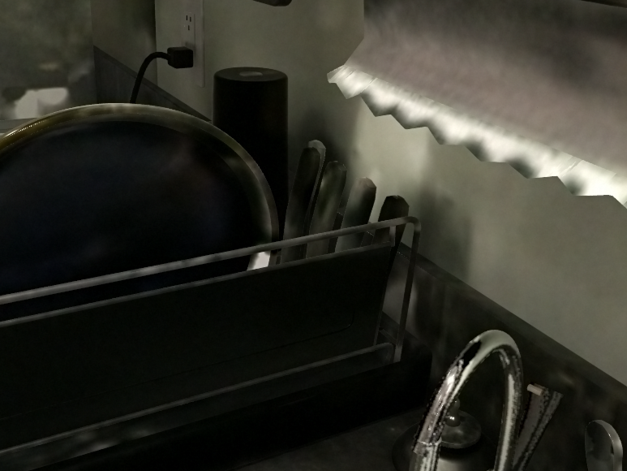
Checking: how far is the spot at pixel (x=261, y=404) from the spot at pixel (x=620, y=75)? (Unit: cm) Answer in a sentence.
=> The distance from the spot at pixel (x=261, y=404) to the spot at pixel (x=620, y=75) is 35.2 cm.
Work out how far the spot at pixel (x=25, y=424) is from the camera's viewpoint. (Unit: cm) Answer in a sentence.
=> In camera coordinates, the spot at pixel (x=25, y=424) has a depth of 45.4 cm.
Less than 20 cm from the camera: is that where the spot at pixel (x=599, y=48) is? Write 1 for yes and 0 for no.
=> 0
